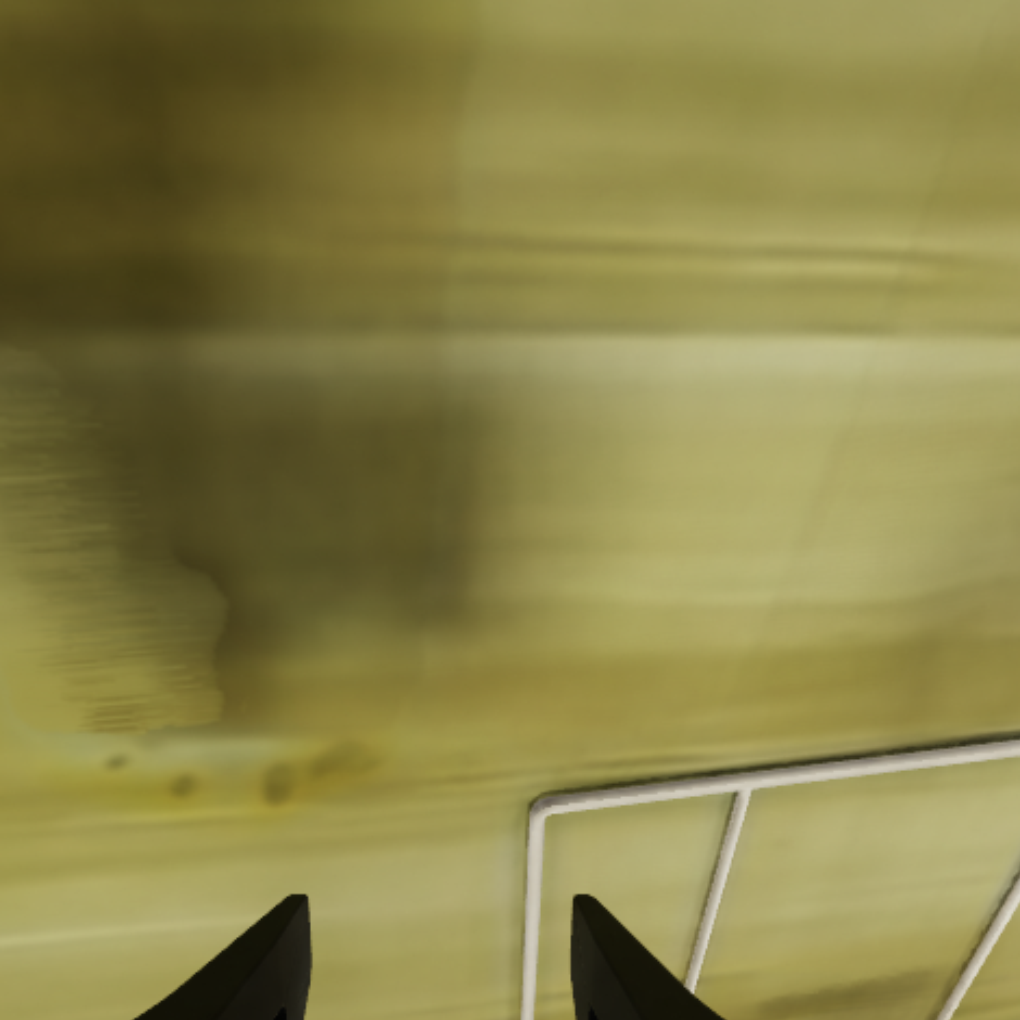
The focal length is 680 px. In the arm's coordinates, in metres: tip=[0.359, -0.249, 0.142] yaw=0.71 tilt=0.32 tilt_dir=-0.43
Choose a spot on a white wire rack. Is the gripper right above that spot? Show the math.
White wire rack: at (537, 840)
Spot straight below the gripper: (409, 652)
Offset right in the image ≈ 0.034 m
Offset up in the image ≈ -0.068 m
Image right, in the arm's axes = (cos(yaw), sin(yaw)) = (cos(0.71), sin(0.71)) = (0.758, 0.652)
Image up, in the arm's axes = (-sin(yaw), cos(yaw)) = (-0.652, 0.758)
Move = offset right · image right + offset up · image up = 0.034 · (0.758, 0.652) + (-0.068) · (-0.652, 0.758) = (0.070, -0.029) m
Goal = tip + move = (0.359, -0.249) + (0.070, -0.029) = (0.429, -0.278) m
Distance to move = √(0.070² + (-0.029)²) = 0.076 m
Lined up (within 0.02 m)? 0.076 ≥ 0.02, so no
